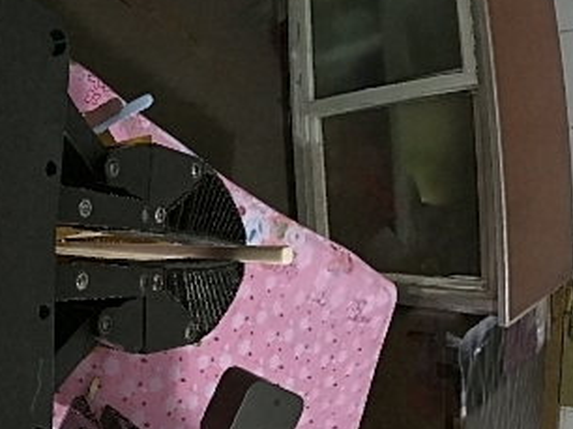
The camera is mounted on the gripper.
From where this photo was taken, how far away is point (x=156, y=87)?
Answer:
1.25m
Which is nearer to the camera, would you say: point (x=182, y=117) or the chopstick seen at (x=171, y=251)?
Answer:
the chopstick seen at (x=171, y=251)
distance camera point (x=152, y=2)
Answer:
1.22m
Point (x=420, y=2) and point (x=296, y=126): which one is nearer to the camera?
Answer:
point (x=420, y=2)
